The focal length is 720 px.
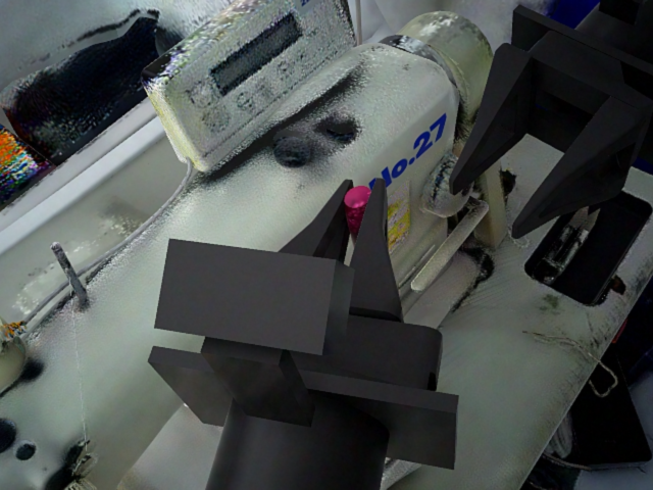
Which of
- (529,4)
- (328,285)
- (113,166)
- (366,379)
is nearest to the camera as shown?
(328,285)

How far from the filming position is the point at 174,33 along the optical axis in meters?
0.99

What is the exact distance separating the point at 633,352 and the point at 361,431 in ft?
2.32

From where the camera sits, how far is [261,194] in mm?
420

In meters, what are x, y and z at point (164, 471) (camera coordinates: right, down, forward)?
(-0.121, 0.169, 0.539)

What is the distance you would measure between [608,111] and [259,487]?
25.0cm

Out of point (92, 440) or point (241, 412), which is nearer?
point (241, 412)

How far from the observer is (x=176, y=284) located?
173mm

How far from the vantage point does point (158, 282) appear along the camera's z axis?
0.39 metres

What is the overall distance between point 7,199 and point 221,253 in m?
0.64

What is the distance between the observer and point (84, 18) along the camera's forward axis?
1.01m

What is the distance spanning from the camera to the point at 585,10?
4.520ft

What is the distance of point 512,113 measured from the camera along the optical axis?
40.0 cm

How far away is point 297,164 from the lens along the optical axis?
1.399 feet

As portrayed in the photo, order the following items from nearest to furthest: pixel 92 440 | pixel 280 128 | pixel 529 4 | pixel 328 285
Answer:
pixel 328 285 → pixel 92 440 → pixel 280 128 → pixel 529 4

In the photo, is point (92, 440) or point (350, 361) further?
point (92, 440)

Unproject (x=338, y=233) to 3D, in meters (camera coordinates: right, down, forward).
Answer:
(0.005, -0.005, 0.301)

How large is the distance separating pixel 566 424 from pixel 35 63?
0.82 m

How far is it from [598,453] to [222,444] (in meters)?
0.65

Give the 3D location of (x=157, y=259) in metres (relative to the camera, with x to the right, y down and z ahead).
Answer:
(-0.093, 0.008, 0.398)

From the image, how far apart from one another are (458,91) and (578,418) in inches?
17.64

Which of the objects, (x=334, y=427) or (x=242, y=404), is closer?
(x=242, y=404)

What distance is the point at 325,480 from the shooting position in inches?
8.62
